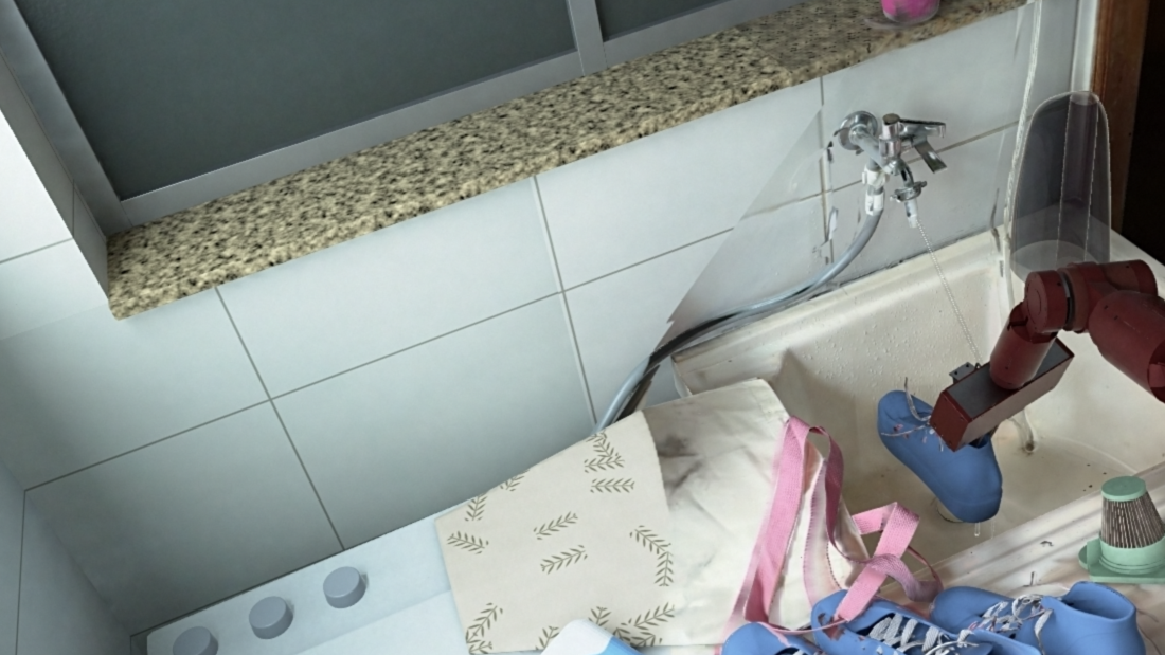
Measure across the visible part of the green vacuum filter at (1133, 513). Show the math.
Actual span ≈ 10.2 cm
Edge pixels: (1133, 476), (1133, 582)
Span in the image = 582 − 476 = 106 px
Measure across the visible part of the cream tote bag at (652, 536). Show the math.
Actual span ≈ 41.3 cm
Edge pixels: (451, 585), (840, 491)
Span in the image = √((840 − 451)² + (585 − 491)²) = 400 px
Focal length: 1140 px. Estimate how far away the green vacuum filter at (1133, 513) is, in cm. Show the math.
Distance = focal length × actual span / span in the image = 1140 × 10.2 / 106 = 109.7 cm
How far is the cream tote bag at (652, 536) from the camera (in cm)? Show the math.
Distance = focal length × actual span / span in the image = 1140 × 41.3 / 400 = 117.7 cm
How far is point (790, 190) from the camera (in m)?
1.343
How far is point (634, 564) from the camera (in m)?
1.171
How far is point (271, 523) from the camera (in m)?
1.331
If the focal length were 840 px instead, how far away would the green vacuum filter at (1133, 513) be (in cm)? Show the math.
Distance = focal length × actual span / span in the image = 840 × 10.2 / 106 = 80.8 cm
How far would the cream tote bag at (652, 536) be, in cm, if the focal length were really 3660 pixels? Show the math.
Distance = focal length × actual span / span in the image = 3660 × 41.3 / 400 = 377.9 cm
